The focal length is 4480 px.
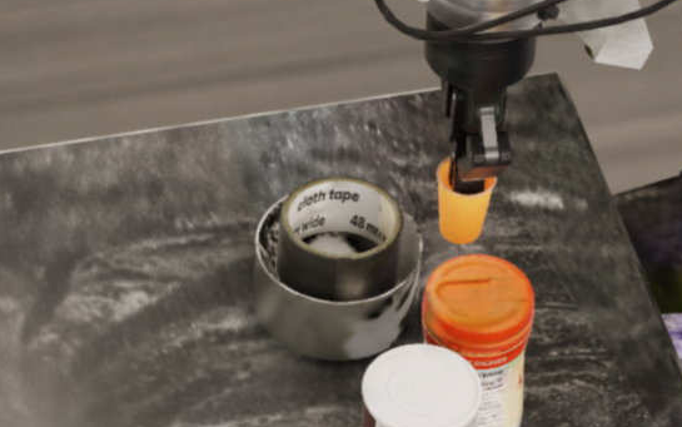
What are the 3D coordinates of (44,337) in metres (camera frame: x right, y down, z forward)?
(-0.210, 0.088, 3.176)

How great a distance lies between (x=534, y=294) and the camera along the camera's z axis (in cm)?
322.8

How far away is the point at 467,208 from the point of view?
10.047ft

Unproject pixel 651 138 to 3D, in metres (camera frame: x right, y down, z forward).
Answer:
(0.328, -0.079, 4.735)

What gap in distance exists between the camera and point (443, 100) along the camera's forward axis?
3.031 meters

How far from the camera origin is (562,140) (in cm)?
334.1

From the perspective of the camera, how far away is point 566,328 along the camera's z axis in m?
3.206

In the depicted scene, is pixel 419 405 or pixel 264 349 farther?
pixel 264 349

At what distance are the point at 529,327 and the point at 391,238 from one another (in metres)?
0.179

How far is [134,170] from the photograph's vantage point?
3297mm

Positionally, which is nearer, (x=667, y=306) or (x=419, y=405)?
(x=419, y=405)

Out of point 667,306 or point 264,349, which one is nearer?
point 264,349

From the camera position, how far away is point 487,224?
3.276 m

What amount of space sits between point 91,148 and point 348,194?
0.752ft

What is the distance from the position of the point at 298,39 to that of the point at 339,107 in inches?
57.72

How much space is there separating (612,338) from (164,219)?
339 mm

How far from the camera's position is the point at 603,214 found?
3.288m

